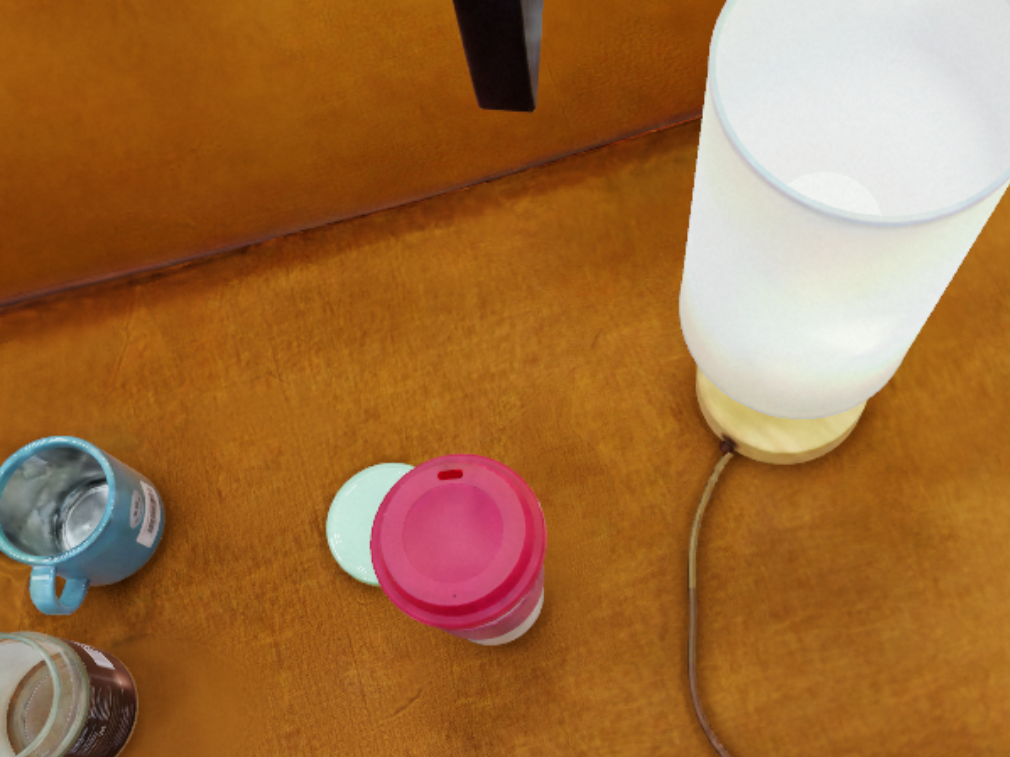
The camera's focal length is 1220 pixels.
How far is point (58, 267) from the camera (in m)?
0.869
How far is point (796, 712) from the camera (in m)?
0.803
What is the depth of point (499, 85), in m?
0.144
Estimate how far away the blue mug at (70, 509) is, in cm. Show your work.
Physical span ≈ 10.8 cm
Endpoints: (28, 443), (117, 581)
Span in pixels = √((117 − 28)² + (581 − 443)²) = 164 px
Depth = focal length × physical span ÷ span in pixels = 1220 × 10.8 ÷ 164 = 80.3 cm
